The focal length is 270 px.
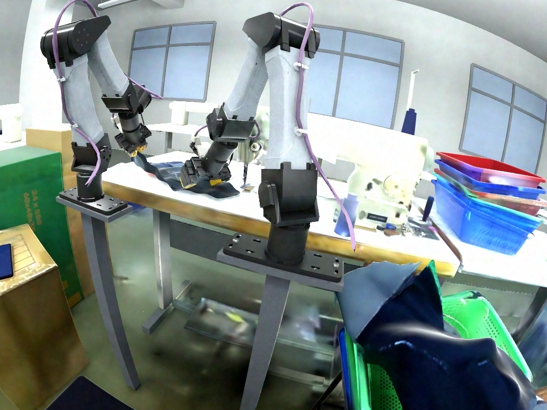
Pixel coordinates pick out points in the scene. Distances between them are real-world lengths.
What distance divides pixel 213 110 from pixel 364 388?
69.4 cm

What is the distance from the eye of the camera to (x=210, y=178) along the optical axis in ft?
2.26

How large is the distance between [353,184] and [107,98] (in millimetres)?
689

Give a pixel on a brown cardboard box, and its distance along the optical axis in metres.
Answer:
[6, 338], 0.439 metres

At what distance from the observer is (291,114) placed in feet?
1.24

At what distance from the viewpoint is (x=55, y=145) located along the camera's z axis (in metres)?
0.88

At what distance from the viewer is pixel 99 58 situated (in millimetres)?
406

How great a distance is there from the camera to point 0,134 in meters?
1.33

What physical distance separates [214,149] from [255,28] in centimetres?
31.1

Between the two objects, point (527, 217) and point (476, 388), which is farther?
point (527, 217)

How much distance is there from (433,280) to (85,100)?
0.79m

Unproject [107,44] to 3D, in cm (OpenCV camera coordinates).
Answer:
(-34.6, -34.1, 41.1)

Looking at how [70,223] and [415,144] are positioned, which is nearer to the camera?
[415,144]

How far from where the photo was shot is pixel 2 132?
105.5 cm

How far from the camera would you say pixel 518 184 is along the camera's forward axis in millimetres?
574

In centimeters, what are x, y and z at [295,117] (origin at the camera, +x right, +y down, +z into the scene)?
(3.4, -12.9, 37.9)

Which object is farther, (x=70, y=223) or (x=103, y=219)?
(x=70, y=223)

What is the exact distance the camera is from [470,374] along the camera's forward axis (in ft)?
0.83
